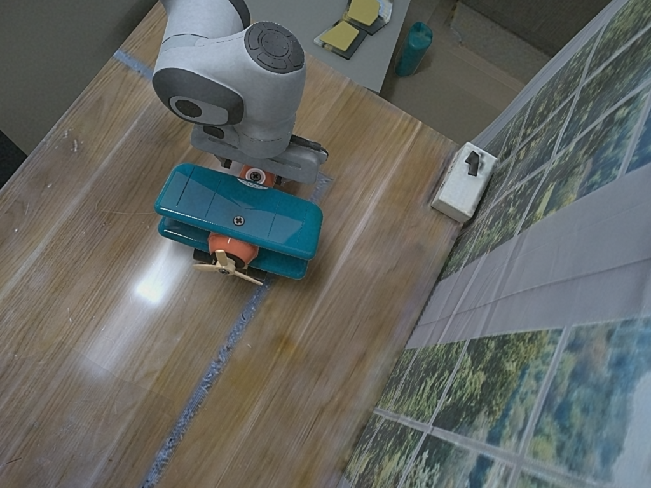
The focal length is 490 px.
(1) Give the 3D distance separating the teal cylinder at (404,58) and the small white box at (475,164).
Solution: About 1134 mm
(2) Give the 3D distance separating the point at (524,311) and the point at (267,485).
Solution: About 529 mm
(3) Give the 3D distance separating the point at (58,267) and the point at (511,323).
Solution: About 713 mm
